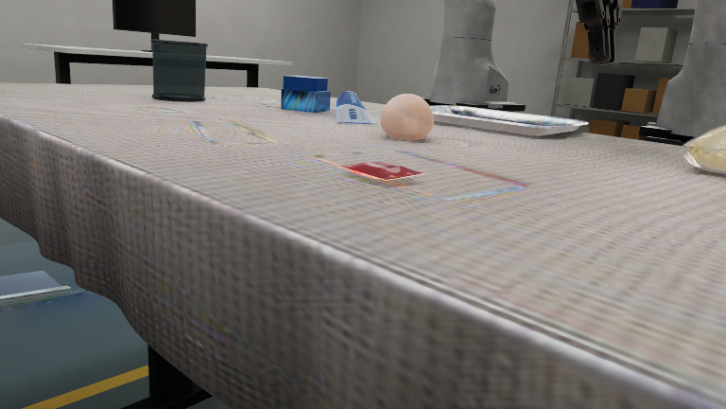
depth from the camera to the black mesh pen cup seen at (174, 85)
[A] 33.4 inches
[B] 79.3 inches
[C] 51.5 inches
[A]
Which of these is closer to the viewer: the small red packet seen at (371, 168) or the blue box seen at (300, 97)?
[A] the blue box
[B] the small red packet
[B]
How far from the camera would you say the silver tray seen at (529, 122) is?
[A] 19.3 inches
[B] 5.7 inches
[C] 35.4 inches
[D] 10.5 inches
[C]
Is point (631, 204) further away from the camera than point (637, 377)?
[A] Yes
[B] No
[A]
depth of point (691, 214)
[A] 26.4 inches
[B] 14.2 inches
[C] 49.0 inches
[B]
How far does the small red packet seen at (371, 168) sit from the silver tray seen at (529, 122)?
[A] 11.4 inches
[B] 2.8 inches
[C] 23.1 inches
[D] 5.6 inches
[C]
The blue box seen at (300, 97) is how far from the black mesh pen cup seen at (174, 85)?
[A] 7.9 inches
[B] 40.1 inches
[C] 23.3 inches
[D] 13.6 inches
[A]
